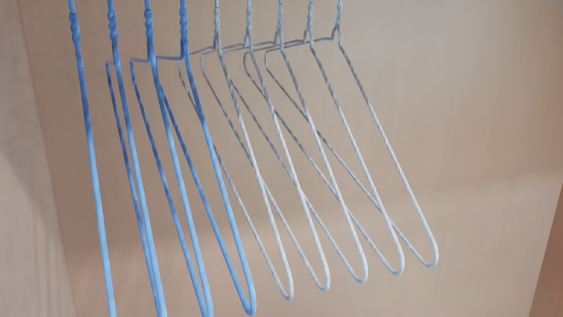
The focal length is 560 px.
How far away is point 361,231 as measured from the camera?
1.471 feet

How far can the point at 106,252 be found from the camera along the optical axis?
35.4 cm

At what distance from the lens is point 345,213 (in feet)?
1.33

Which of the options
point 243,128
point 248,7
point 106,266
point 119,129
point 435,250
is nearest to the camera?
point 106,266

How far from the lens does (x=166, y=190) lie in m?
0.48

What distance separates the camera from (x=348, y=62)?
0.49 metres

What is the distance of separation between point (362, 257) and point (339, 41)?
0.21 metres

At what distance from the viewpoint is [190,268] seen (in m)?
0.40

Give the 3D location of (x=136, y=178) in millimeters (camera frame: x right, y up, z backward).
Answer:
(-101, -14, -389)

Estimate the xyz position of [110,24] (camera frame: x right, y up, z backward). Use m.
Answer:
(-0.134, 0.104, -0.436)

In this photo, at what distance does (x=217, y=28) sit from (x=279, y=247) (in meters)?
0.20

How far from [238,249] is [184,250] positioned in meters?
0.07

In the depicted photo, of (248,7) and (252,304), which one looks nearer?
(252,304)

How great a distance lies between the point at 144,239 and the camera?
0.43m

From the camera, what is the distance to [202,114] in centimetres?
43.6

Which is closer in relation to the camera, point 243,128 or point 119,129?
point 243,128

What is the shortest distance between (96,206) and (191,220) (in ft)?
0.21

